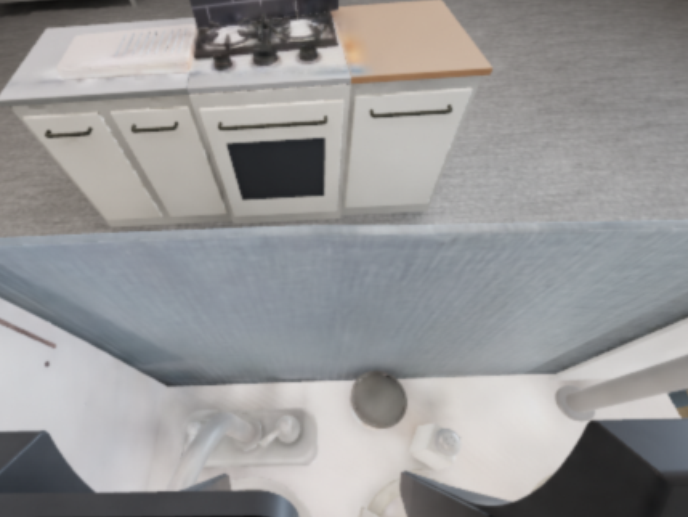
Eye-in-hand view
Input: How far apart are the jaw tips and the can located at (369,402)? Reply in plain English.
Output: Straight-line range from the fingertips to the can located at (369,402): 24cm.
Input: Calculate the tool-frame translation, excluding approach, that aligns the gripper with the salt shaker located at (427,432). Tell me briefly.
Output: You'd move 12cm right and 13cm down.
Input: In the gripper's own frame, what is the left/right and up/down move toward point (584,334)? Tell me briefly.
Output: Move the gripper 25cm right and 1cm down.
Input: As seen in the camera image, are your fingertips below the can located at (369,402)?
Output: Yes.
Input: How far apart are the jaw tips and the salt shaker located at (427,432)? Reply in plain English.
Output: Straight-line range from the fingertips to the salt shaker located at (427,432): 24cm.
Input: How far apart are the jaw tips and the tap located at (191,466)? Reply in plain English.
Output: Straight-line range from the fingertips to the tap located at (191,466): 14cm.
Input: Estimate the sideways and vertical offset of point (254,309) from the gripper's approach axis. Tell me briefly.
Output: It's 4cm left and 3cm up.
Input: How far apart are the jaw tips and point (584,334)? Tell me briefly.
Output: Straight-line range from the fingertips to point (584,334): 29cm.
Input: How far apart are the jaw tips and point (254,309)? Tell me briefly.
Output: Straight-line range from the fingertips to point (254,309): 13cm.
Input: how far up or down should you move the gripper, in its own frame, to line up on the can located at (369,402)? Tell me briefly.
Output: Move 12cm down.
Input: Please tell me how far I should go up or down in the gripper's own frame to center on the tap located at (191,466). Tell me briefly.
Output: Shift 8cm down.
